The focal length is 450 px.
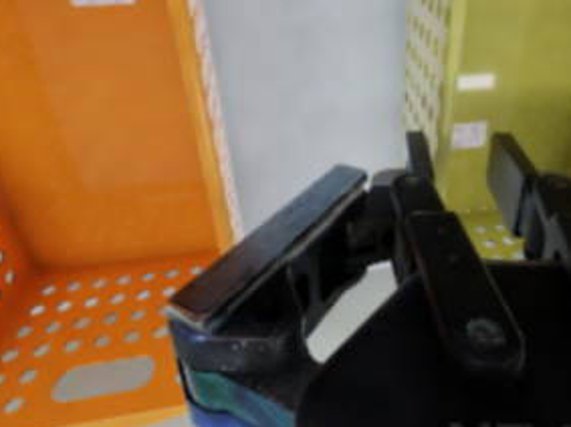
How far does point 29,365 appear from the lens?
29.7cm

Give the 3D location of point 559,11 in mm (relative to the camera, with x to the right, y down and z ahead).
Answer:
(177, -131, 239)

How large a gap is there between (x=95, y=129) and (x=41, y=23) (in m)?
0.06

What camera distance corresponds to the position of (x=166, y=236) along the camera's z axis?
34.0 centimetres

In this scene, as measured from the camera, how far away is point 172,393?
0.883 ft

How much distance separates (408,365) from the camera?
0.243ft

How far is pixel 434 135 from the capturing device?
194mm

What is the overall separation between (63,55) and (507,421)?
0.28 m

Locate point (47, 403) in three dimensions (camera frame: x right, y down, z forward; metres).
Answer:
(-0.113, 0.090, 0.278)

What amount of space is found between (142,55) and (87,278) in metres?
0.16

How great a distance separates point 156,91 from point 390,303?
0.23 meters

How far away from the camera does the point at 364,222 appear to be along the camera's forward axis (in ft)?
0.38

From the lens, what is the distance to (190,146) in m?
0.30

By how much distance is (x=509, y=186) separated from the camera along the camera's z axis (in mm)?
132

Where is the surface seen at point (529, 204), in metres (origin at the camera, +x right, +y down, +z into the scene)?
(0.072, -0.004, 0.118)

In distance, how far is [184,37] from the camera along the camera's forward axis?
0.15 metres

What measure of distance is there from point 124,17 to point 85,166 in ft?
0.32
